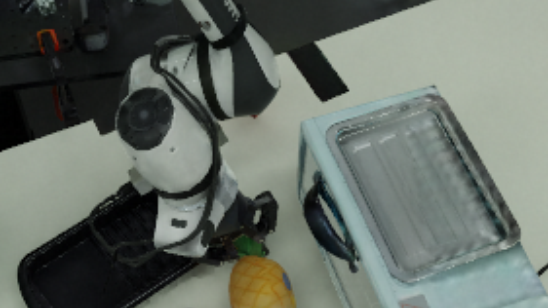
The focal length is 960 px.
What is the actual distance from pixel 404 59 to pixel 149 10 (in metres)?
0.409

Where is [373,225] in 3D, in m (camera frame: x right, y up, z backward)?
(0.116, -0.083, -1.122)

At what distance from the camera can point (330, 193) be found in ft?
3.817

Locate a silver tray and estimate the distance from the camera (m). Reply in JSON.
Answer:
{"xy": [385, 164], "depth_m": 1.180}

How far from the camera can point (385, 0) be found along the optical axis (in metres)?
2.658

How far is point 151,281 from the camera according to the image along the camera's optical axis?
1300mm

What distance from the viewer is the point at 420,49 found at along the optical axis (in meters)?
1.545

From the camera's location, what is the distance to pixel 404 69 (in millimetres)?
1522

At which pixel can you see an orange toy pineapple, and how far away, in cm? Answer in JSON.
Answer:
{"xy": [252, 307], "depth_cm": 121.0}

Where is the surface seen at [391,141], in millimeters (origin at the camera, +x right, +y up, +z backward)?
(144, 15, -1197)

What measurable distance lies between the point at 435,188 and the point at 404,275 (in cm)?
12.9

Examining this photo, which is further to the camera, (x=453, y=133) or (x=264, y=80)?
(x=453, y=133)

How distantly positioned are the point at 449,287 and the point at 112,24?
71.2 cm

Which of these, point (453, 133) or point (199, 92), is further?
point (453, 133)

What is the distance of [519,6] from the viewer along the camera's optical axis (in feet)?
5.249

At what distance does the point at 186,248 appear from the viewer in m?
1.112

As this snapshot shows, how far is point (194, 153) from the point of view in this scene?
1054mm

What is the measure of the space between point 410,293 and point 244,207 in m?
0.240
